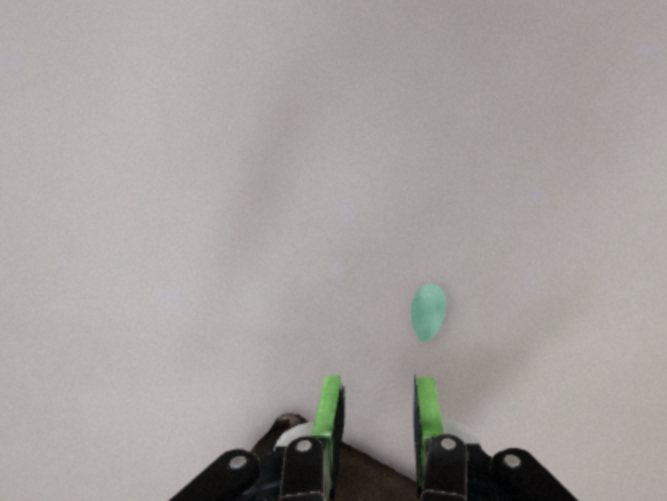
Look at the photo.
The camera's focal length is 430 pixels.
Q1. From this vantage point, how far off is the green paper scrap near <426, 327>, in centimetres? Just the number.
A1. 20.0

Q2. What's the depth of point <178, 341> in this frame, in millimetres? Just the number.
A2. 224

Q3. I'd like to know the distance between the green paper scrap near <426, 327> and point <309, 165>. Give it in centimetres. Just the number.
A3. 9.2

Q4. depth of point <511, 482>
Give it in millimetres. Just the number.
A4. 112

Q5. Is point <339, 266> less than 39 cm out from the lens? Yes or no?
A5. yes

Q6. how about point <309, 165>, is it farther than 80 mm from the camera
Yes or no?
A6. yes

